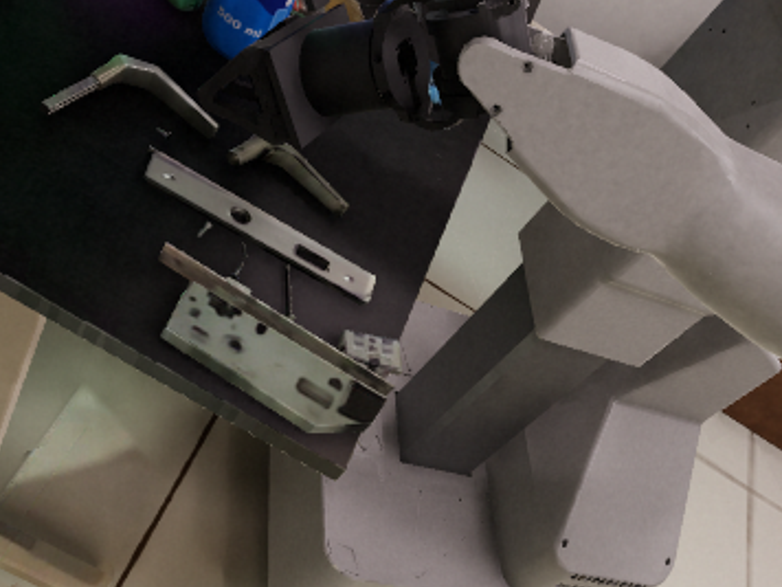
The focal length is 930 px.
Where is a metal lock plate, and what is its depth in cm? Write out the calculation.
Position in the image: (211, 192)
Edge pixels: (149, 163), (371, 290)
Size in pixels = √((371 - 149)² + (290 - 163)²) = 256 px
True size ≈ 18.3 cm
Depth = focal length × true size / size in pixels = 930 × 18.3 / 256 = 66.5 cm
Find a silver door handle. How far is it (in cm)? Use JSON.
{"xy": [159, 84], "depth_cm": 69.7}
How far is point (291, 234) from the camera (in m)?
0.690
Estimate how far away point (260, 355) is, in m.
0.605
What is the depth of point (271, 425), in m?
0.601
